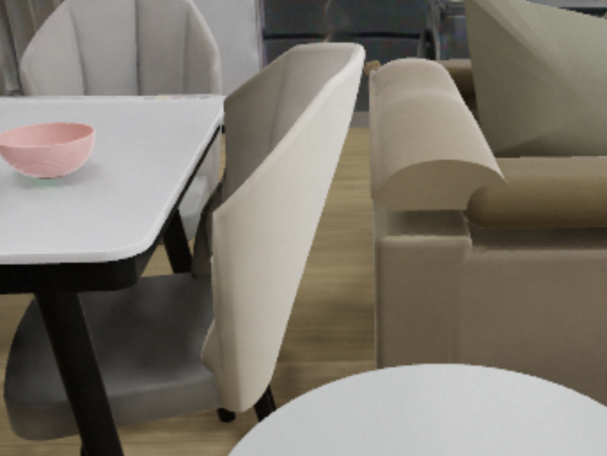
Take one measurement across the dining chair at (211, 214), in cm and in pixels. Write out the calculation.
True span ~ 59.5 cm
Endpoints: (159, 420), (247, 79)
Apparent span = sqrt((247 - 159)**2 + (420 - 79)**2) = 352 px
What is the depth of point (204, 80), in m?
1.950
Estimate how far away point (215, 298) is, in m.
1.067
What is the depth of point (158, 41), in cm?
202.2
